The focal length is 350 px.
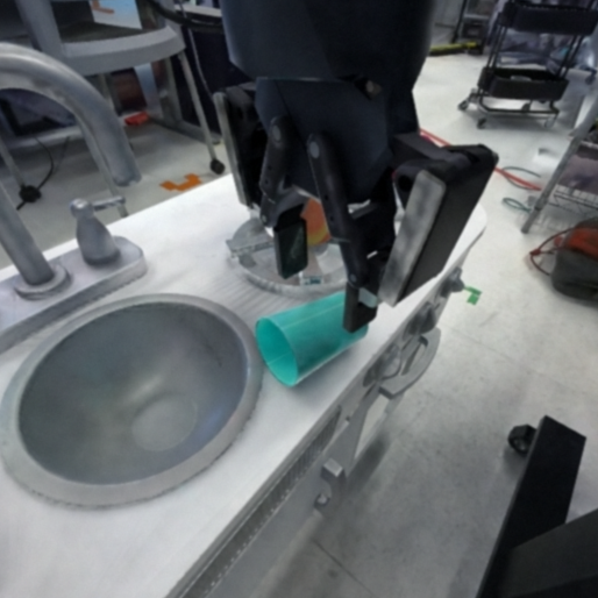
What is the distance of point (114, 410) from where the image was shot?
0.278 m

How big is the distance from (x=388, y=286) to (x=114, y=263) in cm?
25.0

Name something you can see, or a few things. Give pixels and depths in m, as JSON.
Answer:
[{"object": "stove knob", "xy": [392, 357], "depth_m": 0.309}, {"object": "faucet handle", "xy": [93, 234], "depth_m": 0.287}, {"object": "tap spout", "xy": [5, 70], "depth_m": 0.192}, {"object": "teal toy cup", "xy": [304, 329], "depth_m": 0.216}, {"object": "gray sink bowl", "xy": [118, 379], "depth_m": 0.290}]

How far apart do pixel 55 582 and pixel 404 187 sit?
0.748 ft

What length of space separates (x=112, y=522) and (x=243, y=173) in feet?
0.653

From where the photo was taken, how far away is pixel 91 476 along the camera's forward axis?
219mm

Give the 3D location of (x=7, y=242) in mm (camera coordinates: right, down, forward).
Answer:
(-197, -37, 244)

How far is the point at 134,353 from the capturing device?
29.8cm

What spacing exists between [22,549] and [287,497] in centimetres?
16.7

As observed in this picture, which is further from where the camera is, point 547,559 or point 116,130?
point 547,559

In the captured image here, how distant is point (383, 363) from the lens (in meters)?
0.300

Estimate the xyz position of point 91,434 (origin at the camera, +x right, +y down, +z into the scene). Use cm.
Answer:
(-15.3, 10.1, 25.5)

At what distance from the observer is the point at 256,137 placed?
0.210m

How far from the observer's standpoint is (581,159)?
1111mm

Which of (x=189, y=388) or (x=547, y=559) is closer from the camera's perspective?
(x=189, y=388)

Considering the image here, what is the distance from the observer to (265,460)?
0.199 m

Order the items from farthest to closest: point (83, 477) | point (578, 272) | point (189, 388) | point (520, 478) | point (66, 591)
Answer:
1. point (578, 272)
2. point (520, 478)
3. point (189, 388)
4. point (83, 477)
5. point (66, 591)

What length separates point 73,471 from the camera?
21.4cm
